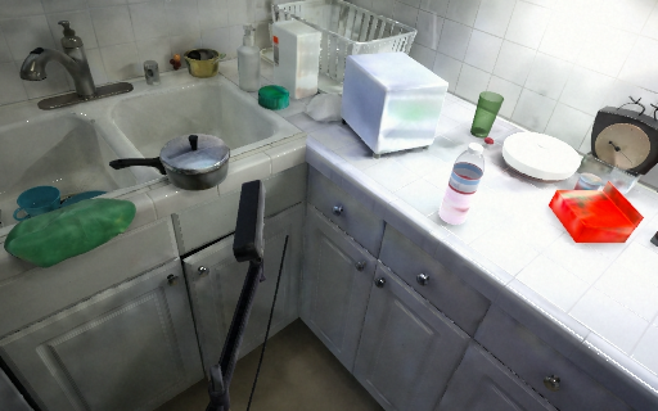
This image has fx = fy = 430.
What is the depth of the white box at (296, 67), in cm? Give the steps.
Physical size ≈ 24.0 cm
Edge pixels: (296, 20), (296, 99)
Apparent size = 99 - 20 = 79 px
Depth = focal length * physical size / apparent size = 430 * 24.0 / 79 = 130.6 cm
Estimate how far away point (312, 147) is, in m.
1.170
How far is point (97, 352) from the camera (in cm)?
109.2
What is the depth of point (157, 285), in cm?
110.5
